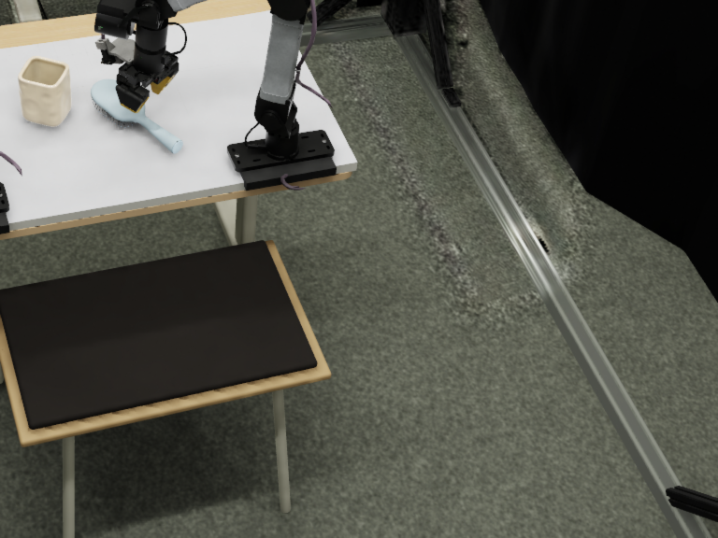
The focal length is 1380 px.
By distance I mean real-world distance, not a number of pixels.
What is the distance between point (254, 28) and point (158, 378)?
0.816 metres

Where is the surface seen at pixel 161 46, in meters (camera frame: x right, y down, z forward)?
(-0.357, -0.403, 2.501)

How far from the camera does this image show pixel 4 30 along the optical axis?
2872 mm

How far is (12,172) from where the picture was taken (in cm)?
256.6

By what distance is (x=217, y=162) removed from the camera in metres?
2.641

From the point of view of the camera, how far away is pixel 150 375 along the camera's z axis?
100.88 inches

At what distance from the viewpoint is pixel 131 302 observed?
267.9cm

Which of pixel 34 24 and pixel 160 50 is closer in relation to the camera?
pixel 160 50

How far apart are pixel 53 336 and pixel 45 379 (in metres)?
0.103

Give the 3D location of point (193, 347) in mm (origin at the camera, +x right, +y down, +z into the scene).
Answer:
(-312, 149, 2618)

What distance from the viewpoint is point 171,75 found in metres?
2.598

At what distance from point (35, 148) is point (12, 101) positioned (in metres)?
0.145

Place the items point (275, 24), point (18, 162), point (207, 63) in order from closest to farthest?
point (275, 24)
point (18, 162)
point (207, 63)

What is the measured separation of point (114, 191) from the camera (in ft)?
8.397

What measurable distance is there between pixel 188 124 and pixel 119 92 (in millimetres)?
188

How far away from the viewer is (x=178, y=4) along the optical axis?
240.9 centimetres
